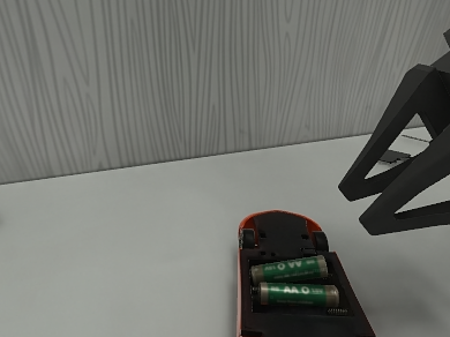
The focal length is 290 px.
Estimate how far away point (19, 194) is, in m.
0.352
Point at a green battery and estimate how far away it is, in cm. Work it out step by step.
Location: (279, 293)
Edge pixels: (258, 293), (339, 296)
Apparent size = √((339 − 258)² + (296 − 293)²) = 81 px
Actual size ≈ 5.0 cm
Depth = focal length × actual size ÷ apparent size = 290 × 5.0 ÷ 81 = 17.9 cm
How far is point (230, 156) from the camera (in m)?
0.453
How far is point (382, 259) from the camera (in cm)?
25.8
